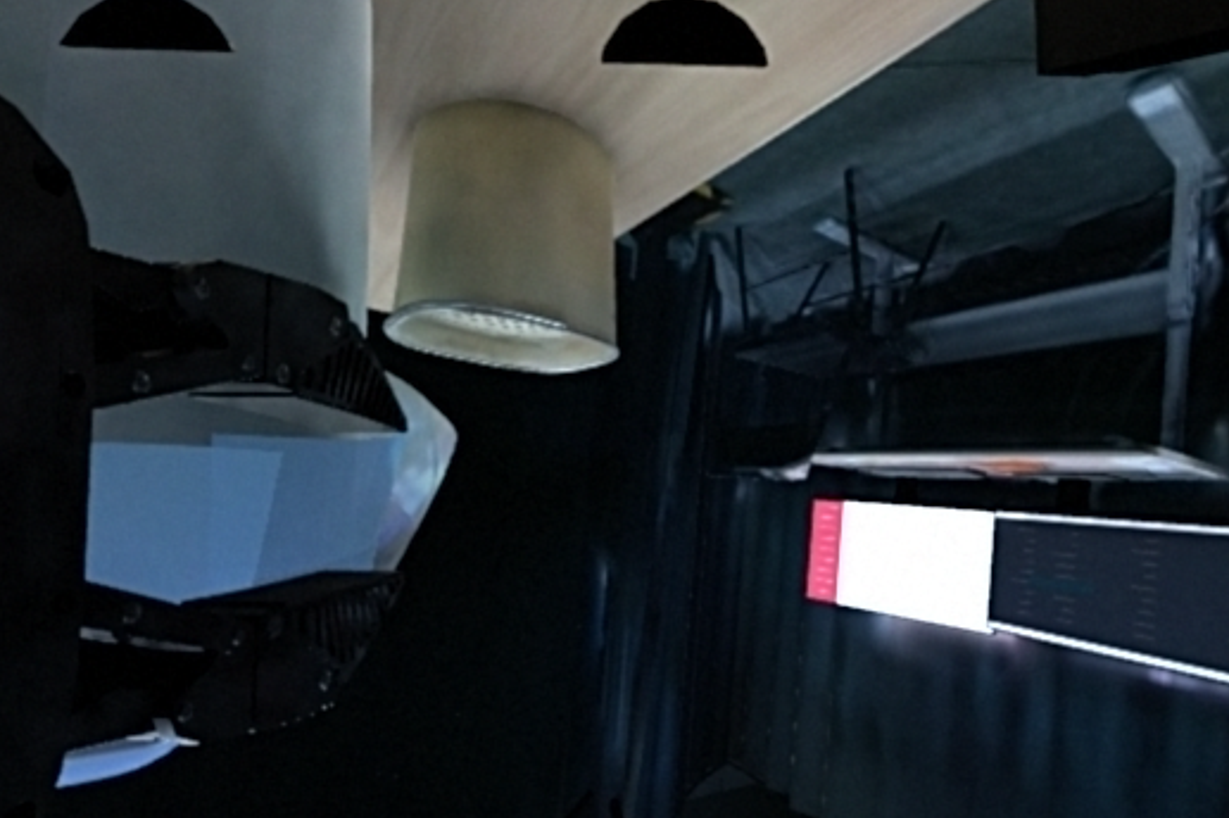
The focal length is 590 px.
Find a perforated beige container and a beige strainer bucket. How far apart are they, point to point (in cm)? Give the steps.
Perforated beige container: at (414, 324), depth ~ 43.3 cm
Beige strainer bucket: at (498, 191), depth ~ 34.0 cm
Difference across the image ~ 9.5 cm
Depth difference = 43.3 - 34.0 = 9.3 cm
Distance = sqrt(difference across the image**2 + depth difference**2) = sqrt(9.5**2 + 9.3**2) = 13.3 cm
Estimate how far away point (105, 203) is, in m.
0.146
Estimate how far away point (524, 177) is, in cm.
34.4
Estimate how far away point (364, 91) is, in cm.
20.8
